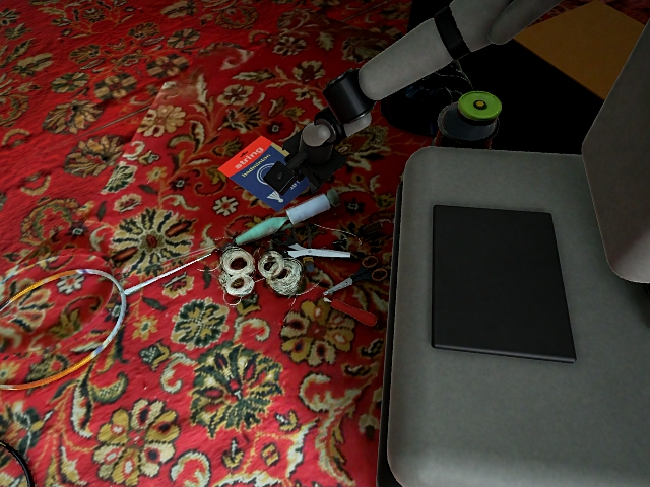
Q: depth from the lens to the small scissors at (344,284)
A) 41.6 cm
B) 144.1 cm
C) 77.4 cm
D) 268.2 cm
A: C
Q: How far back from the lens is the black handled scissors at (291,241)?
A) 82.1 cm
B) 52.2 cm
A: A
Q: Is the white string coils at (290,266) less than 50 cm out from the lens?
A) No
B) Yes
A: A
